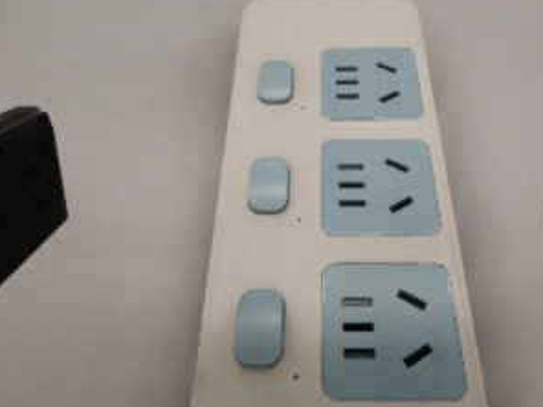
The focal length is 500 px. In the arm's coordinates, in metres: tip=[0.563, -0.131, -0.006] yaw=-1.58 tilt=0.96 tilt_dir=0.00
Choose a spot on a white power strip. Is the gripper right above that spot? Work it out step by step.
White power strip: pixel (307, 343)
Going straight down, the gripper lands at: (312, 262)
Gap right in the picture ≈ -0.002 m
Gap up in the picture ≈ -0.021 m
Picture right, in the arm's axes = (cos(yaw), sin(yaw)) = (cos(-1.58), sin(-1.58)) = (-0.009, -1.000)
Picture up, in the arm's axes = (-sin(yaw), cos(yaw)) = (1.000, -0.009)
Move = gap right · picture right + gap up · picture up = -0.002 · (-0.009, -1.000) + (-0.021) · (1.000, -0.009) = (-0.021, 0.002) m
Target = tip + move = (0.563, -0.131) + (-0.021, 0.002) = (0.542, -0.129) m
Distance to move = √((-0.021)² + 0.002²) = 0.021 m
Lined up (within 0.02 m)? 0.021 ≥ 0.02, so no
